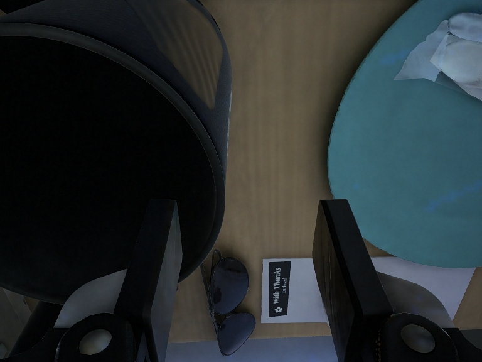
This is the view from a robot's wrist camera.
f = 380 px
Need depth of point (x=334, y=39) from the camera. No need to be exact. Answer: about 27 centimeters
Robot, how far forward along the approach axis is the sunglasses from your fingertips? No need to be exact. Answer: about 17 centimeters
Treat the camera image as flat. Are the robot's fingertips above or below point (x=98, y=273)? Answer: above
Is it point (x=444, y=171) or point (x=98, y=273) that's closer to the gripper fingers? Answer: point (x=98, y=273)
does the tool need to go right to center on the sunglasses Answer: nope
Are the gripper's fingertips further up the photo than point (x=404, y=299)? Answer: yep
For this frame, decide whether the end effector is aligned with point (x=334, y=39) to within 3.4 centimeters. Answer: nope
